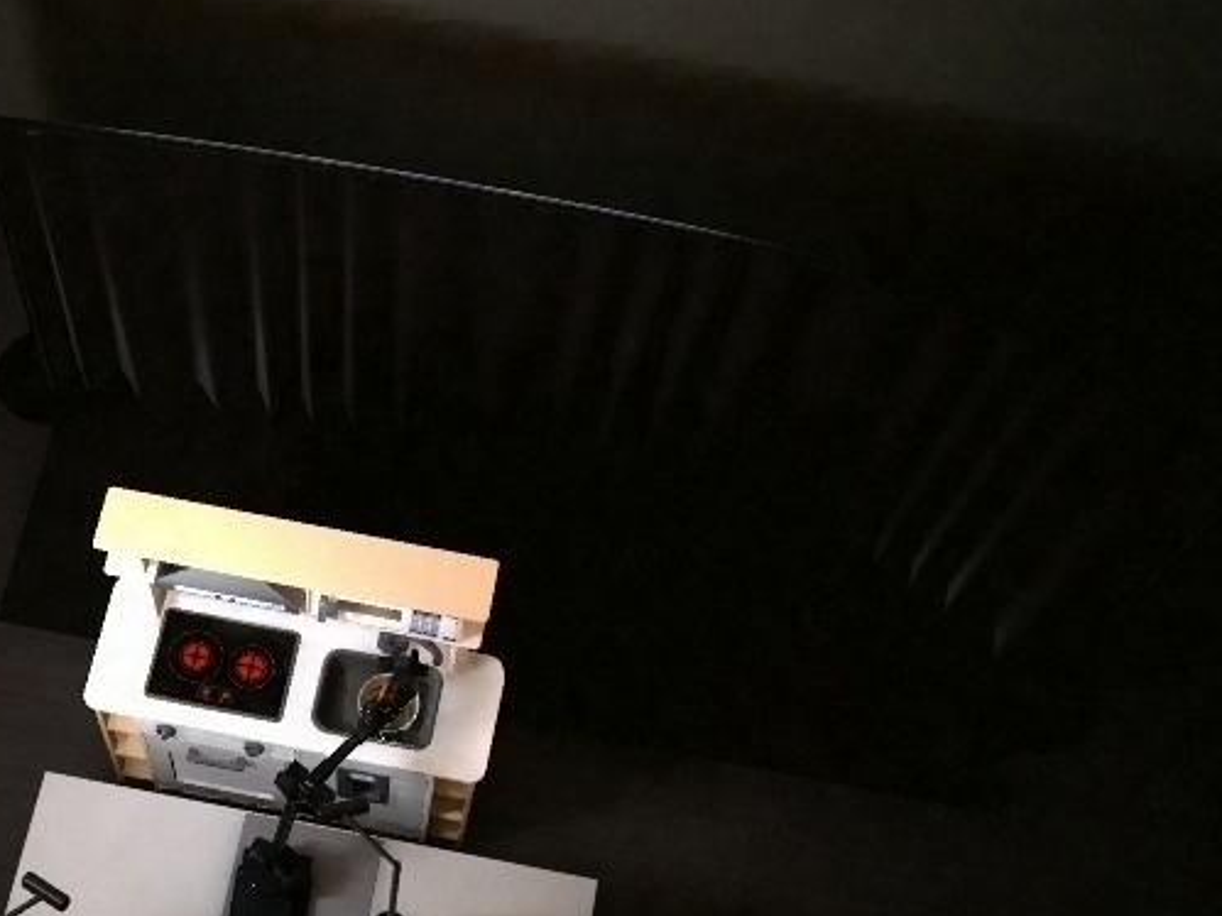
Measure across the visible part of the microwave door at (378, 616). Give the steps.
Physical size ~ 26.9 cm
Edge pixels: (311, 604), (455, 631)
Apparent size = sqrt((455 - 311)**2 + (631 - 604)**2) = 147 px
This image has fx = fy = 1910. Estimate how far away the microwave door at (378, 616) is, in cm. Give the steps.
Depth = focal length * physical size / apparent size = 1910 * 26.9 / 147 = 349.5 cm
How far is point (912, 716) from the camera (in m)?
4.39
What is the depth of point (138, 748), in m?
4.07
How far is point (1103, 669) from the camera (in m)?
4.47
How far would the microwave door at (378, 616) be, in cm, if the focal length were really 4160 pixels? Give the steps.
Depth = focal length * physical size / apparent size = 4160 * 26.9 / 147 = 761.3 cm
